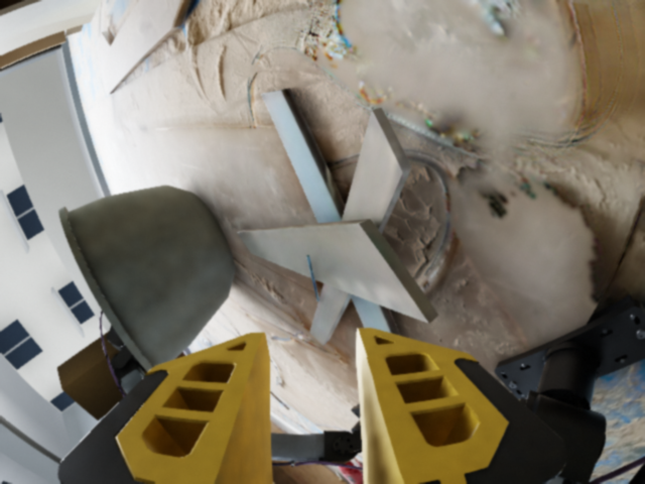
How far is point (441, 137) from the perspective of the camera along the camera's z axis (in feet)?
0.826

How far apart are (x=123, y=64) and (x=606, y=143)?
1040mm

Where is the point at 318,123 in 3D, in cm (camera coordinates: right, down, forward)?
(-0.4, -13.7, 34.0)

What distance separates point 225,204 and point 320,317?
308 millimetres

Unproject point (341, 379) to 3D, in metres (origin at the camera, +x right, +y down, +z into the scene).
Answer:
(0.042, 0.312, 0.653)

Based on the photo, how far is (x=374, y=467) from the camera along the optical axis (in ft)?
0.175

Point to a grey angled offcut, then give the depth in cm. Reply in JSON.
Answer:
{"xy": [341, 251], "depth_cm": 33.3}

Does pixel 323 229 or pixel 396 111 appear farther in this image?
pixel 323 229

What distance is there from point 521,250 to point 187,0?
0.601 meters

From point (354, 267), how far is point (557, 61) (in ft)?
0.891

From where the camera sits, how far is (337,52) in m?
0.274

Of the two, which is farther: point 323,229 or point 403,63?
point 323,229

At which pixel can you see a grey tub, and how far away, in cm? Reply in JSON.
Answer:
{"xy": [170, 279], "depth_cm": 53.5}

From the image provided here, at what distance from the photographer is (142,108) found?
715 millimetres

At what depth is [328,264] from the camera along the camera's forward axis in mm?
364

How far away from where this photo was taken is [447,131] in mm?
245

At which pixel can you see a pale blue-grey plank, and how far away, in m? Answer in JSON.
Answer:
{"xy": [281, 106], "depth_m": 0.343}

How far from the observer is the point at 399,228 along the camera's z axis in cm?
33.8

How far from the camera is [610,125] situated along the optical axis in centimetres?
14.3

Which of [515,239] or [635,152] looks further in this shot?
[515,239]
